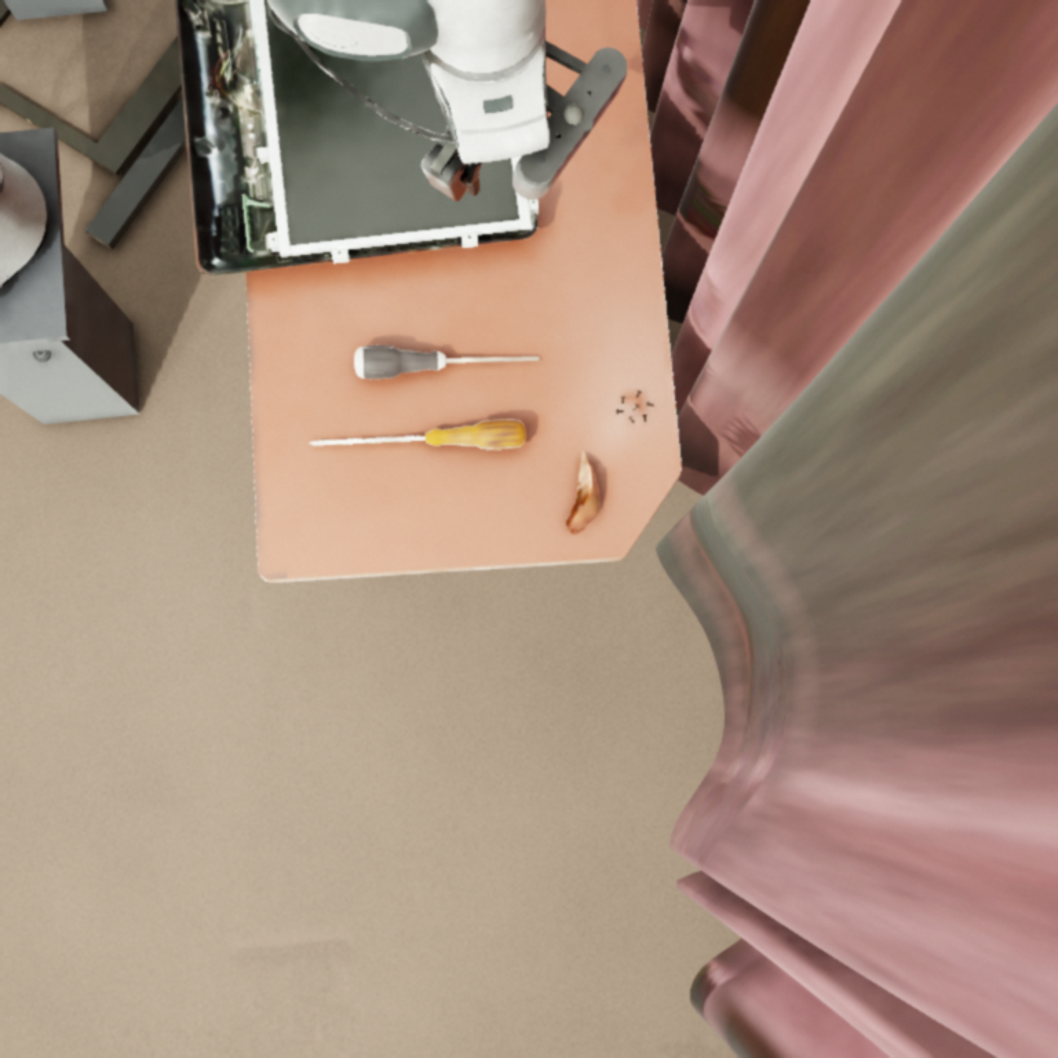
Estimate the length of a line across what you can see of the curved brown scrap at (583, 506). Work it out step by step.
Physical size: about 6.8 cm
Edges: (577, 535), (593, 469)
Size in the image = sqrt((593 - 577)^2 + (535 - 469)^2) = 68 px
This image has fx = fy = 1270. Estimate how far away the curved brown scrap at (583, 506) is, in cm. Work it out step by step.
Depth = focal length * physical size / size in the image = 1270 * 6.8 / 68 = 127.0 cm
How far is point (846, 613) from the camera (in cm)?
100.1
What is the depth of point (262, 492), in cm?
128.2
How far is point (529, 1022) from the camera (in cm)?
165.5
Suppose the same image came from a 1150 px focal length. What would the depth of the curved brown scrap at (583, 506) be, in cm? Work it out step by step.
Depth = focal length * physical size / size in the image = 1150 * 6.8 / 68 = 115.0 cm
